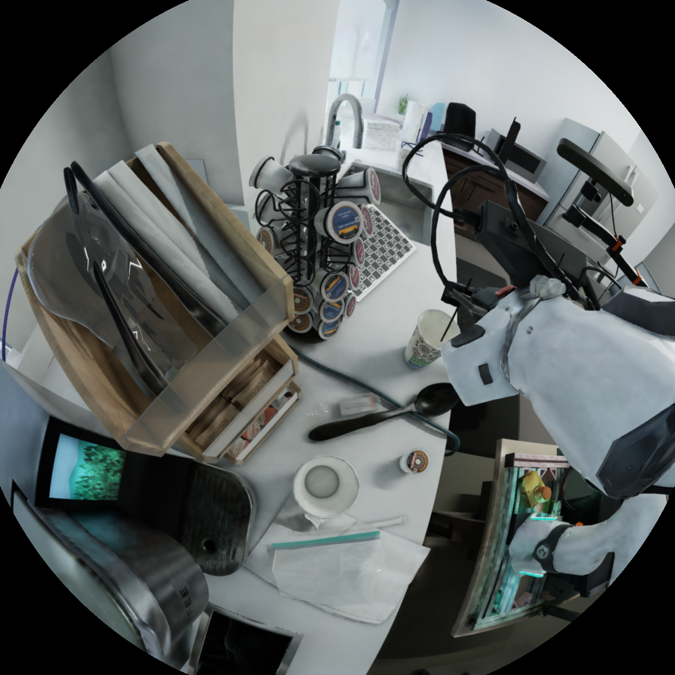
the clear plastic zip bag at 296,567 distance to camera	0.284 m
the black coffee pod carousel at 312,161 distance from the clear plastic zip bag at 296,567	0.580 m
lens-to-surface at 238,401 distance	0.277 m
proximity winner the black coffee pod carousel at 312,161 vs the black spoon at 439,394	The black coffee pod carousel
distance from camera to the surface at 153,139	0.413 m
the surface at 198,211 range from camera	0.169 m
